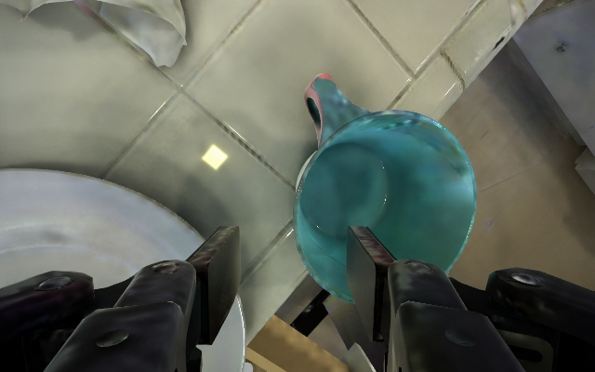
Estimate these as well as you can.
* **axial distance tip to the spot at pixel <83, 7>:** 6 centimetres.
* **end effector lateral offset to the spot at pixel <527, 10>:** 17 centimetres to the right.
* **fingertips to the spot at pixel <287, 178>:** 1 centimetre to the left, then 2 centimetres up, then 9 centimetres forward.
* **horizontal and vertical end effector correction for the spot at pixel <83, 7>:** 11 centimetres to the left, then 11 centimetres up.
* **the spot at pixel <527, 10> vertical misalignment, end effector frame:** 14 centimetres up.
